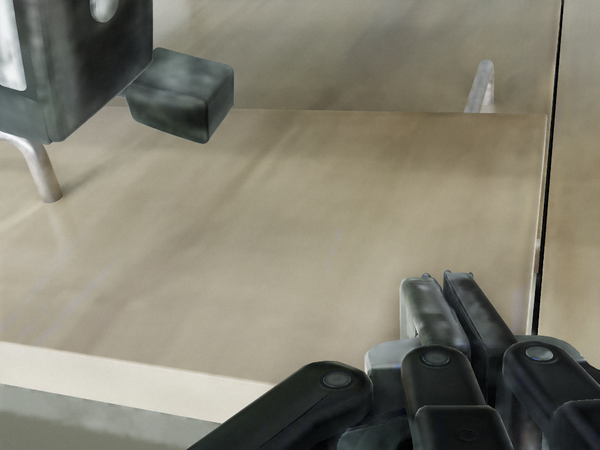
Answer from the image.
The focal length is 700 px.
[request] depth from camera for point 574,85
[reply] 42.9 cm
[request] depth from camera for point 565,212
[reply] 32.3 cm
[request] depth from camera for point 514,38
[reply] 50.2 cm
